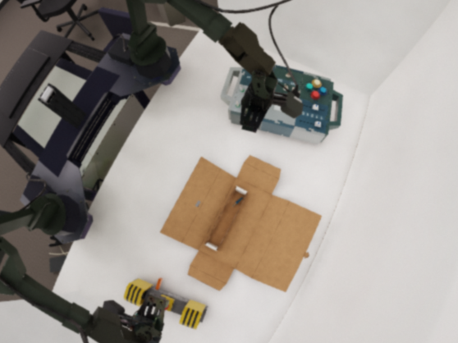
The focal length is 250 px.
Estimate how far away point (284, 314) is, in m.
0.619
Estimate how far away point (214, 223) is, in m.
0.727
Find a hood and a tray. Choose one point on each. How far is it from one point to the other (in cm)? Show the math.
Hood: pixel (189, 311), depth ≈ 55.6 cm
Tray: pixel (221, 228), depth ≈ 71.9 cm
Difference in the image plane ≈ 21.1 cm
Depth difference = 71.9 − 55.6 = 16.3 cm
Total distance = √(difference in the image plane² + depth difference²) = √(21.1² + 16.3²) = 26.7 cm
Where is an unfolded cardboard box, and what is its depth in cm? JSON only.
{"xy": [276, 224], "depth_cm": 69.3}
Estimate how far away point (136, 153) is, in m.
0.819
